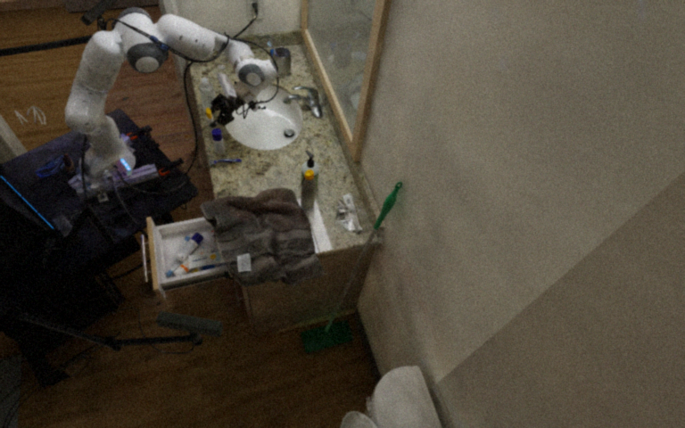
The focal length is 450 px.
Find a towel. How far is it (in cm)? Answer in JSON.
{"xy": [248, 241], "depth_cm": 157.7}
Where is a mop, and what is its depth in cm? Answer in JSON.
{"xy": [336, 333], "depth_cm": 230.7}
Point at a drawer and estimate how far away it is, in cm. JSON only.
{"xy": [160, 240], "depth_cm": 169.0}
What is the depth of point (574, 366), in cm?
81.0
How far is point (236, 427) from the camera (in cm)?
204.4
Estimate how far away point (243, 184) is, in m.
1.769
